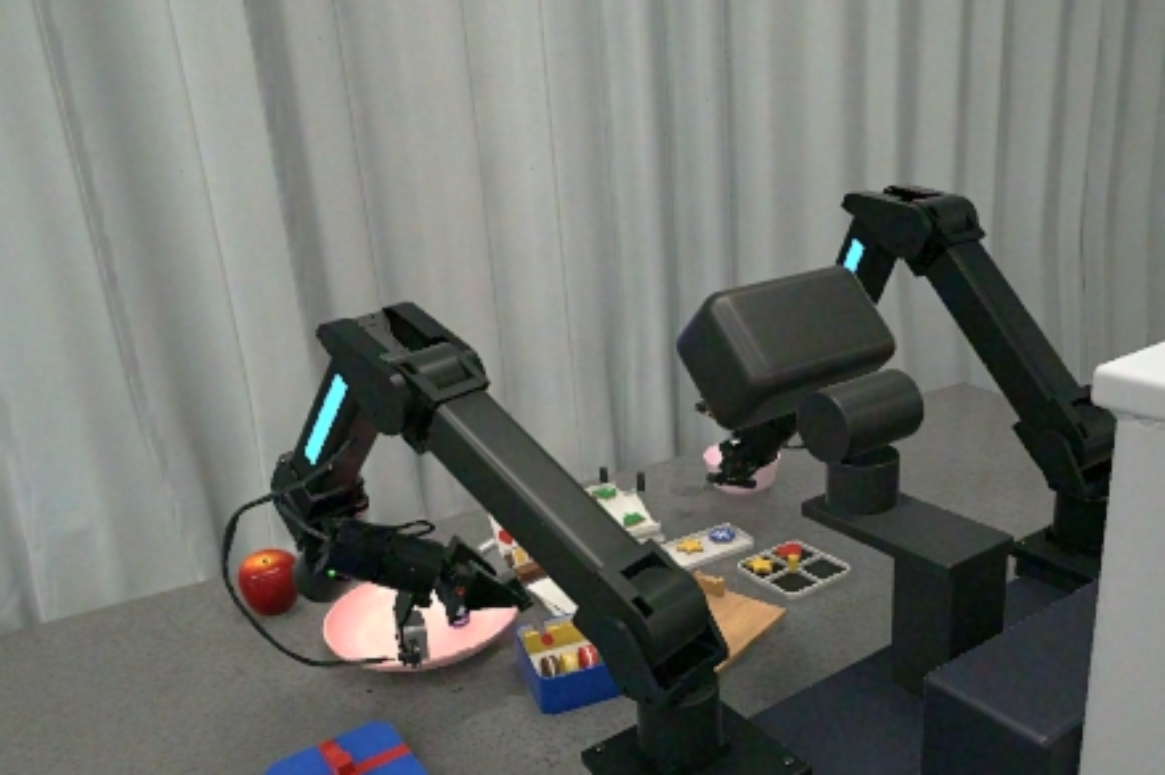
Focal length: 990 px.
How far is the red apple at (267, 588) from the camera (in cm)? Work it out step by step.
Physical span ≈ 8.8 cm
Endpoints: (265, 549), (270, 617)
Span in the image = √((270 − 265)² + (617 − 549)²) = 68 px
Distance from the camera = focal length × physical span / span in the image = 990 × 8.8 / 68 = 128.1 cm
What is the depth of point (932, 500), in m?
1.475
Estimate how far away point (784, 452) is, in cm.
169.2
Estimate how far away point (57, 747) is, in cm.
105.0
